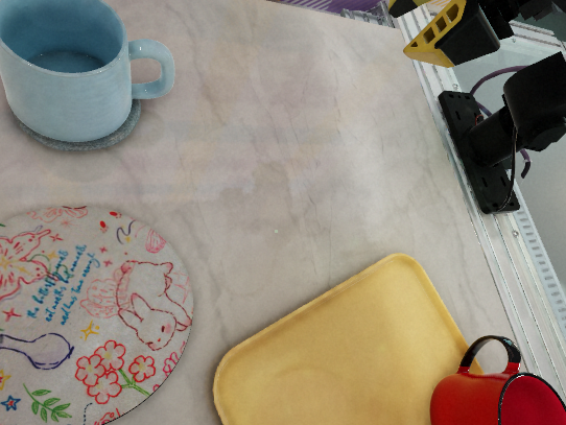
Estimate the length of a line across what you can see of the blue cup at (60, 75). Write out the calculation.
Real size ≈ 12.2 cm
Edge pixels: (25, 124), (110, 6)
Size in the image = √((110 − 25)² + (124 − 6)²) = 145 px
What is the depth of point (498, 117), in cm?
48.5
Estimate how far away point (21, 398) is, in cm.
25.7
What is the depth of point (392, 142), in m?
0.51
